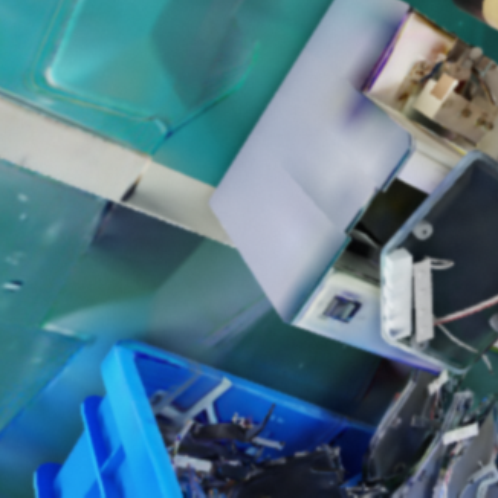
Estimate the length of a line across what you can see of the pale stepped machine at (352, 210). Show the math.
True size ≈ 19.3 cm
Endpoints: (309, 329), (425, 15)
Size in pixels = sqrt((425 - 309)^2 + (329 - 15)^2) = 335 px
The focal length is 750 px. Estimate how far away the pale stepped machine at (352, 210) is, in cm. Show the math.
Distance = focal length * true size / size in pixels = 750 * 19.3 / 335 = 43.2 cm
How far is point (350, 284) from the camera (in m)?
0.421
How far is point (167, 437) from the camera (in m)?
0.609
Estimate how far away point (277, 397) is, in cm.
65.4
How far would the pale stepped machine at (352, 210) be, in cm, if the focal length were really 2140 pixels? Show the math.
Distance = focal length * true size / size in pixels = 2140 * 19.3 / 335 = 123.3 cm
